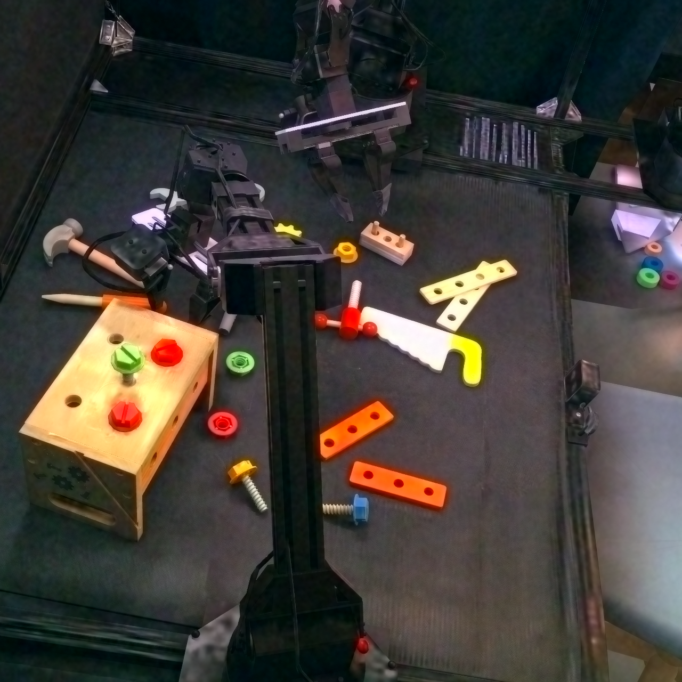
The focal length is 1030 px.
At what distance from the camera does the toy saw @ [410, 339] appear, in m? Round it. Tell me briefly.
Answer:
About 1.3 m.
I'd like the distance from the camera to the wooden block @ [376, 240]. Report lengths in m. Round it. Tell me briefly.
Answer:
The depth is 1.4 m.
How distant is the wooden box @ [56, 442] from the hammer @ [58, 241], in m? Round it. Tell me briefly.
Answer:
Looks like 0.4 m.
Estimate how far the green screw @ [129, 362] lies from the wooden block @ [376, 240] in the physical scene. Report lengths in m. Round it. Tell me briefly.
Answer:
They're about 0.5 m apart.
